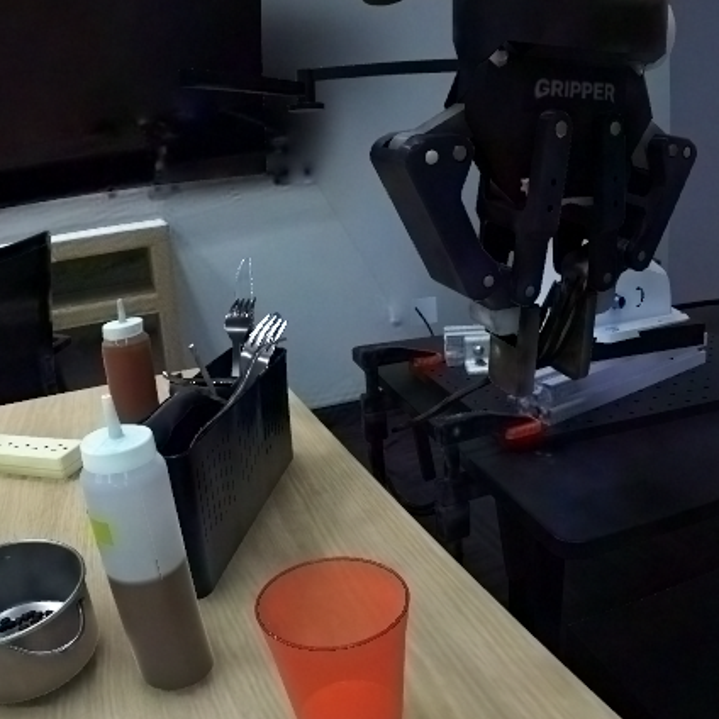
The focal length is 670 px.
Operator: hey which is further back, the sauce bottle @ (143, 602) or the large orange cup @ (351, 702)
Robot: The sauce bottle
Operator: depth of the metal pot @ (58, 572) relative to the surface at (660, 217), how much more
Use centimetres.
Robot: ~18.8 cm
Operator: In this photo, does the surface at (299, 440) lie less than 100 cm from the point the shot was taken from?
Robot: Yep
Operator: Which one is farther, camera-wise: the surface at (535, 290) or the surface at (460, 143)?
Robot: The surface at (535, 290)
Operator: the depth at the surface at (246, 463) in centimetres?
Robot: ~53.2 cm
